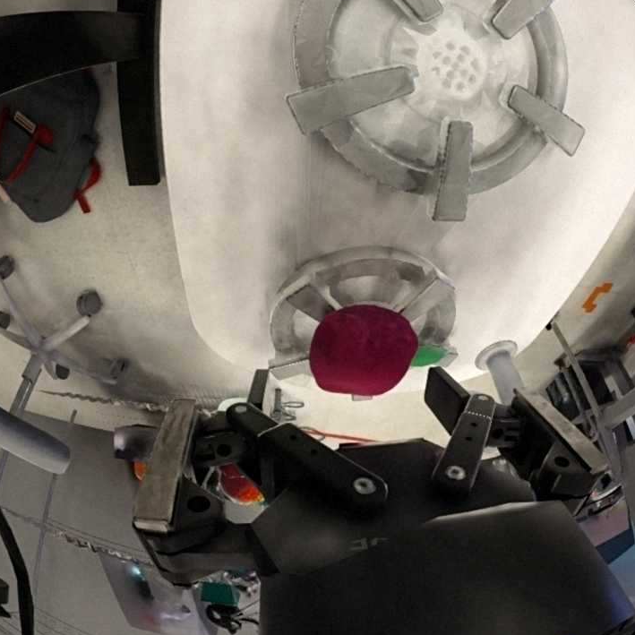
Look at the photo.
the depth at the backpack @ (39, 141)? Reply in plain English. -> The backpack @ (39, 141) sits about 373 mm away.
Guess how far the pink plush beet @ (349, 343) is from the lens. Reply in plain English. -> Its depth is about 125 mm.
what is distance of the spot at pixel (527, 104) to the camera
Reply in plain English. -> I'd estimate 88 mm.
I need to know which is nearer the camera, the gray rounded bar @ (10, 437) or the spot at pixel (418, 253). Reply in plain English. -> The spot at pixel (418, 253), it seems.
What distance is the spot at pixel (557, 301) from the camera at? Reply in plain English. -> 210 mm, roughly.
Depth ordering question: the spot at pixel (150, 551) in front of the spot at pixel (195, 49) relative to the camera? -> yes
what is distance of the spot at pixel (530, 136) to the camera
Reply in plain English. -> The spot at pixel (530, 136) sits about 109 mm away.
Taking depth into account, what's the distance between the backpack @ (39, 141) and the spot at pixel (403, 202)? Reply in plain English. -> That's roughly 701 mm.
